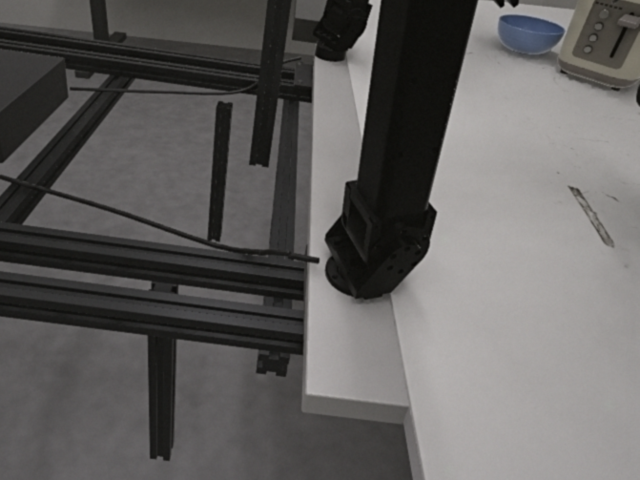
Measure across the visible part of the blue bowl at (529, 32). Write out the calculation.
Actual span: about 12.5 cm
Edges: (497, 29), (559, 41)
Span in the image = sqrt((559 - 497)^2 + (41 - 29)^2) = 63 px
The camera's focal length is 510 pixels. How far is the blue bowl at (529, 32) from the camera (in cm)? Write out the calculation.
Depth = focal length * actual span / span in the image = 510 * 12.5 / 63 = 101.2 cm
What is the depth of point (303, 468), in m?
1.086
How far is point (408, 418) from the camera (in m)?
0.383
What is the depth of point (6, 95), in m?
0.696
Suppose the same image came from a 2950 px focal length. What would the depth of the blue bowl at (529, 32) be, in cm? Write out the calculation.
Depth = focal length * actual span / span in the image = 2950 * 12.5 / 63 = 585.3 cm
